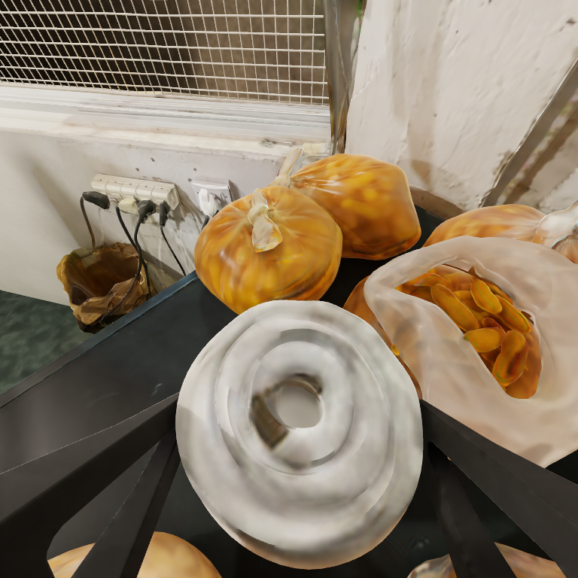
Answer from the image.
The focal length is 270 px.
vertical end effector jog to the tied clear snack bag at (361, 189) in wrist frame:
0.091 m up
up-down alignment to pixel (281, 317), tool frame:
0.033 m up
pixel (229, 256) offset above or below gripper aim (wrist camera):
0.033 m up
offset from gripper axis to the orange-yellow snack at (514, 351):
0.134 m to the right, 0.011 m down
